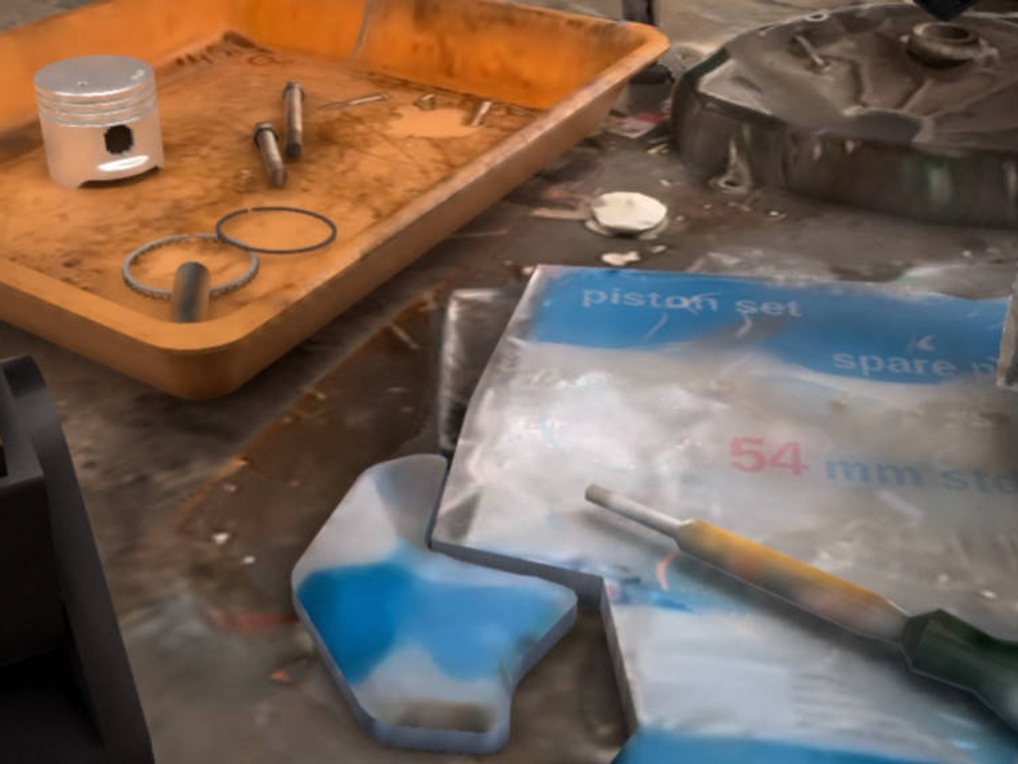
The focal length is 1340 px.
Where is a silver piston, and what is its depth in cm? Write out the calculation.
Position in the image: (100, 123)
Endpoints: (41, 128), (157, 108)
Size in the image = √((157 - 41)² + (128 - 108)²) = 118 px
True size ≈ 5.3 cm
Depth = focal length × true size / size in the image = 1340 × 5.3 / 118 = 60.2 cm
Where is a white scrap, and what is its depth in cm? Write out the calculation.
Position in the image: (621, 217)
Endpoints: (591, 213), (665, 213)
Size in the image = 665 - 591 = 74 px
True size ≈ 3.3 cm
Depth = focal length × true size / size in the image = 1340 × 3.3 / 74 = 59.8 cm
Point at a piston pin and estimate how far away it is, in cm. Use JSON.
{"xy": [187, 292], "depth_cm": 50.8}
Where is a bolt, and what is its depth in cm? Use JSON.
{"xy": [270, 156], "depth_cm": 63.2}
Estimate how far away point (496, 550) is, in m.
0.395
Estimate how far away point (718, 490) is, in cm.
42.1
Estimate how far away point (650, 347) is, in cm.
49.3
